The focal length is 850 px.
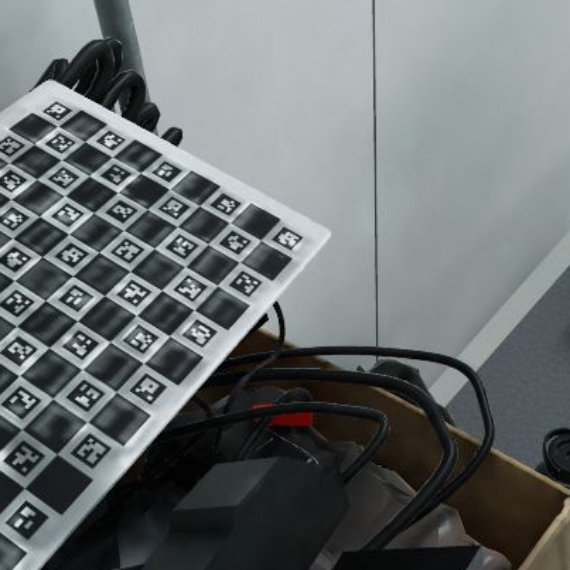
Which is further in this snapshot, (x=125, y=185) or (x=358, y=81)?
(x=358, y=81)

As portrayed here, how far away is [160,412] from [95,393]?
0.099ft

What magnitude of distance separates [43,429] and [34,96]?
0.224 meters

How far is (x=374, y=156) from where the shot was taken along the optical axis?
1185mm

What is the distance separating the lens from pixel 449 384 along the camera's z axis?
170.6 centimetres

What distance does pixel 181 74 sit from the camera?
2.727 feet

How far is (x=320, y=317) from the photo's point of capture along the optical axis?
1.235 m

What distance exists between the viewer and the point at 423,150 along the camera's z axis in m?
1.295

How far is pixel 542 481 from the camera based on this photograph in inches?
16.09

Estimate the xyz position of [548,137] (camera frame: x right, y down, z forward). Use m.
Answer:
(0.500, -0.279, 1.686)

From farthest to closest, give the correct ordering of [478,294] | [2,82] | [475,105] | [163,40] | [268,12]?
[478,294] → [475,105] → [268,12] → [163,40] → [2,82]

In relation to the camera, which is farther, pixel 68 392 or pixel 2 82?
pixel 2 82

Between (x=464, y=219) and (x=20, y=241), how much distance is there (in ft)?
3.885

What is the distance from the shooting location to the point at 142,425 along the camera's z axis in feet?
1.198

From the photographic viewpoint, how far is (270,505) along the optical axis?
33.1cm

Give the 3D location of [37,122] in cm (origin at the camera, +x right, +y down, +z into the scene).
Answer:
(-14.0, -9.2, 48.1)

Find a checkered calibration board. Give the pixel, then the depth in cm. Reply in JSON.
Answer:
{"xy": [13, 253], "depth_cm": 41.7}

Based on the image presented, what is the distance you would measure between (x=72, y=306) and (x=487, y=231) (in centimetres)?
131.4
